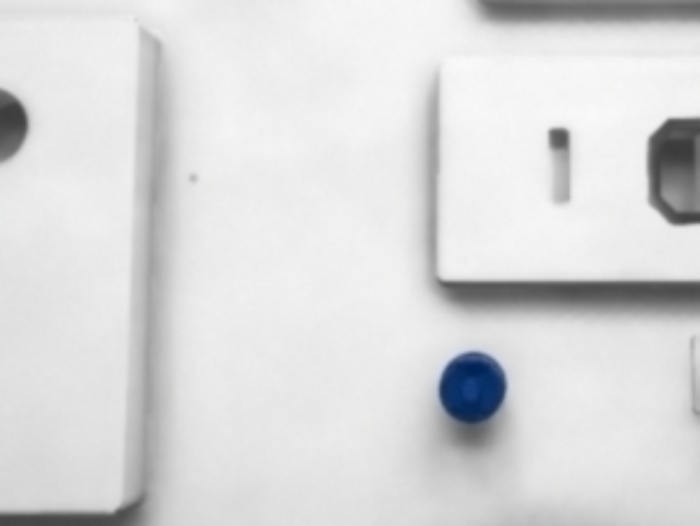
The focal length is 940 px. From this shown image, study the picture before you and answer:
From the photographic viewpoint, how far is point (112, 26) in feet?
0.69

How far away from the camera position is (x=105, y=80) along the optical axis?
0.21m

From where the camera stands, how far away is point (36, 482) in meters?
0.21

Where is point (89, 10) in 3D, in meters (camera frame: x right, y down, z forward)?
(-0.059, -0.059, 0.228)

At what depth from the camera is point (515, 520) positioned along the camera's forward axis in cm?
20.6

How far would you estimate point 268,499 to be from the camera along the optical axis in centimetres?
21.5

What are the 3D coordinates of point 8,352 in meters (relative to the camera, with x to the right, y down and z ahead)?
(-0.070, 0.018, 0.211)

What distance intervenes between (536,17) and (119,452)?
0.13 m

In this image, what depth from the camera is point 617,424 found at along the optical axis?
8.00 inches

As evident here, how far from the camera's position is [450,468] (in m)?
0.21

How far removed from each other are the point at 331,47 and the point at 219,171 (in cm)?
3.8

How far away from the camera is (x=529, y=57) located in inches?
8.02

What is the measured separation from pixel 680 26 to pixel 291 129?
0.09m

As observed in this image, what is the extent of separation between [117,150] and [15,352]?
47 mm
